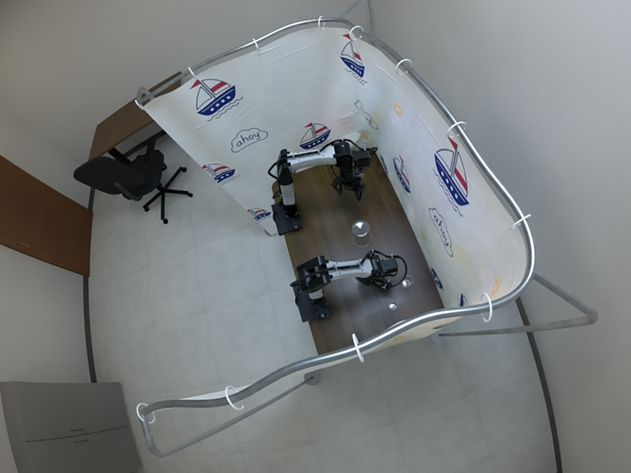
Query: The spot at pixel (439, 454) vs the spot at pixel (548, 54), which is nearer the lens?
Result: spot at pixel (548, 54)
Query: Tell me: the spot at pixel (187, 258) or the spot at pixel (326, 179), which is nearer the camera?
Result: spot at pixel (326, 179)
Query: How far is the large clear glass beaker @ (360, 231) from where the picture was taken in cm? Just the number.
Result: 127
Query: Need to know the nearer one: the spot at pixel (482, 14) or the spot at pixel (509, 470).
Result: spot at pixel (482, 14)
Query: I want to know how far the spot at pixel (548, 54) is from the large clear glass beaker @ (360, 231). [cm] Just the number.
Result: 117
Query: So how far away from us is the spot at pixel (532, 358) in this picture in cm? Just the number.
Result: 157
